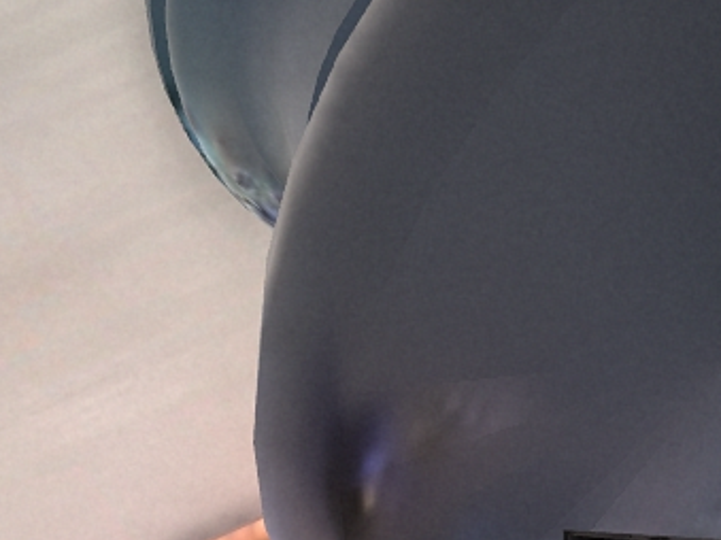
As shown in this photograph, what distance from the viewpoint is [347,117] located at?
0.103 m

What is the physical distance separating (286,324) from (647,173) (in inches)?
1.44

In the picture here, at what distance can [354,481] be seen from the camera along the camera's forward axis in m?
0.104

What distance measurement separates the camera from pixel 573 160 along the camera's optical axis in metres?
0.092

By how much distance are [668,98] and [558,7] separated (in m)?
0.011

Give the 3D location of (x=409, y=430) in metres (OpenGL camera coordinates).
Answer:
(0.004, -0.014, -0.102)

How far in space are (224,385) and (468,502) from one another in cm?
16.5

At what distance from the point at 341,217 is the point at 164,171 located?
0.479ft

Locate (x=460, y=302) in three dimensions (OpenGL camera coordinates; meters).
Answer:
(0.008, -0.003, -0.097)

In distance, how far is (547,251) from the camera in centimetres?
9.5

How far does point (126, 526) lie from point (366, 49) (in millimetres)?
197

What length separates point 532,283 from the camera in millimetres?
96

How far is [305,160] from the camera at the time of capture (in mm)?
116

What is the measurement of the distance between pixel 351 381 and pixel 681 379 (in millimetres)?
29

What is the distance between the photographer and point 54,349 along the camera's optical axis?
0.256 meters

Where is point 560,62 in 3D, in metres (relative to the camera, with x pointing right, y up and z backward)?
(0.016, 0.016, -0.090)

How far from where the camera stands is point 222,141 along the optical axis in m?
0.210

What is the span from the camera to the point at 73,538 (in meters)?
0.277
